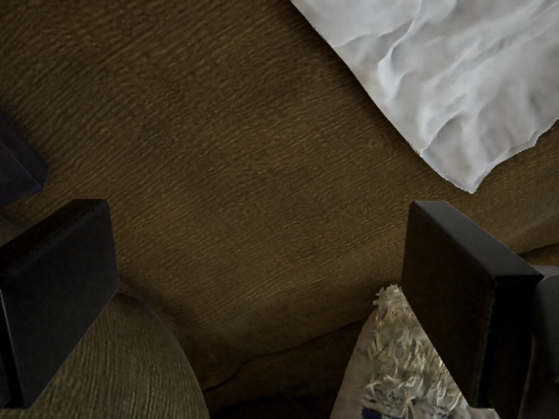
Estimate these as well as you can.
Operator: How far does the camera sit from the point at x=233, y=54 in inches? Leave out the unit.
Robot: 8.7
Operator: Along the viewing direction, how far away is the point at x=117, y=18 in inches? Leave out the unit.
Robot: 7.8
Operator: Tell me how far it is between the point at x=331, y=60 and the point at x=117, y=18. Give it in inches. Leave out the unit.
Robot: 4.3
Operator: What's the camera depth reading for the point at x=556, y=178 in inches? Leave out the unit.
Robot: 12.7
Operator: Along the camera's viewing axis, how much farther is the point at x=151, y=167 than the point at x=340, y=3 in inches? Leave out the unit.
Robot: 2.7
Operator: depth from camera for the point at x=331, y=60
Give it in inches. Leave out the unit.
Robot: 9.1
